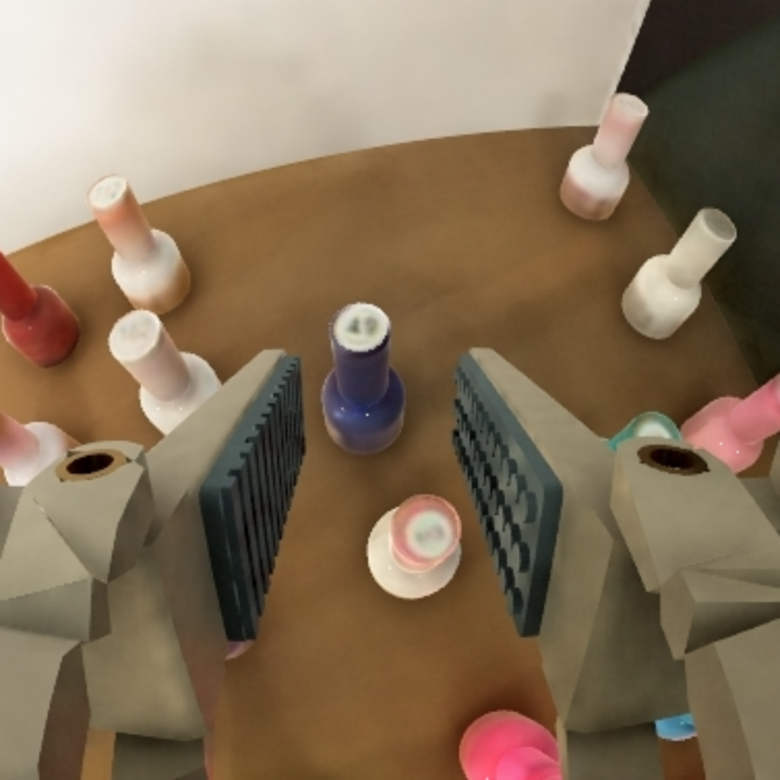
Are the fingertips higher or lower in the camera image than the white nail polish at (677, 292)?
Lower
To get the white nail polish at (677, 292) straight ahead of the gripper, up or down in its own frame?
Up
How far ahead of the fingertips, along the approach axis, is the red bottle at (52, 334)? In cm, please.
Approximately 10.9 centimetres
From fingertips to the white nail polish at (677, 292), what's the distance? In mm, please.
Approximately 165 millimetres
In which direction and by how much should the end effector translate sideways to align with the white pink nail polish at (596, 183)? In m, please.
Right by 0.103 metres
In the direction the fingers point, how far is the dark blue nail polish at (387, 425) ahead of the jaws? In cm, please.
Approximately 7.8 centimetres
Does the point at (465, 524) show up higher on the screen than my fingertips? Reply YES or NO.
NO
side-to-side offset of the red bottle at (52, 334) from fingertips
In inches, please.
Left by 5.4 inches
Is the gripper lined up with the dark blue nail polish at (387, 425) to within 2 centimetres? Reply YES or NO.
NO
